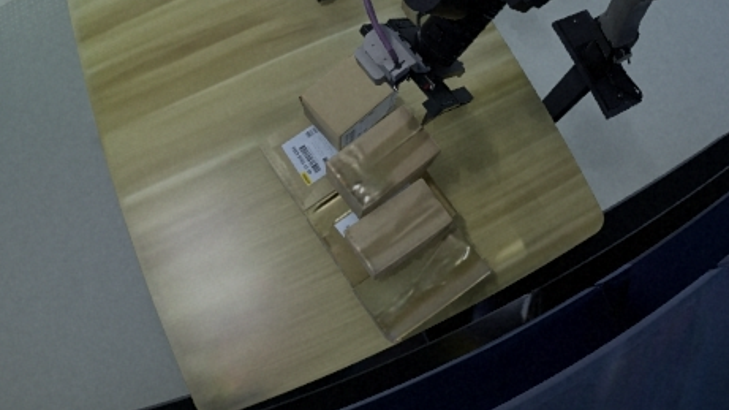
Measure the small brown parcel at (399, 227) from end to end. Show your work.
Real size ~ 13.9 cm
Endpoints: (357, 257), (439, 199)
Apparent size = sqrt((439 - 357)**2 + (257 - 199)**2) = 100 px
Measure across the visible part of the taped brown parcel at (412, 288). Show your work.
Real size ~ 18.2 cm
Endpoints: (370, 318), (472, 247)
Apparent size = sqrt((472 - 370)**2 + (318 - 247)**2) = 124 px
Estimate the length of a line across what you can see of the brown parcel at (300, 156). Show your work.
Real size ~ 13.0 cm
Endpoints: (281, 128), (328, 195)
Apparent size = sqrt((328 - 281)**2 + (195 - 128)**2) = 82 px
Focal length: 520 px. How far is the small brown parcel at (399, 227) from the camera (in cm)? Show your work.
Depth = focal length * real size / apparent size = 520 * 13.9 / 100 = 72.3 cm
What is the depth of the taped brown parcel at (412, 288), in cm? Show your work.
Depth = focal length * real size / apparent size = 520 * 18.2 / 124 = 76.3 cm
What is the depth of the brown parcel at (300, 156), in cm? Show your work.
Depth = focal length * real size / apparent size = 520 * 13.0 / 82 = 82.4 cm
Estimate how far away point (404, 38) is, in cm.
56.5
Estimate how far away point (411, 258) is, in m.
0.730
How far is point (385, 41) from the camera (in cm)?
48.2
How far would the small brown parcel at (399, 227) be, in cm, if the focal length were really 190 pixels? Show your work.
Depth = focal length * real size / apparent size = 190 * 13.9 / 100 = 26.4 cm
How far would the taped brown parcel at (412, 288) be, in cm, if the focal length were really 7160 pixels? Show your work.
Depth = focal length * real size / apparent size = 7160 * 18.2 / 124 = 1050.9 cm
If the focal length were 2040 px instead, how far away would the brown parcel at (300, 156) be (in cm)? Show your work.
Depth = focal length * real size / apparent size = 2040 * 13.0 / 82 = 323.4 cm
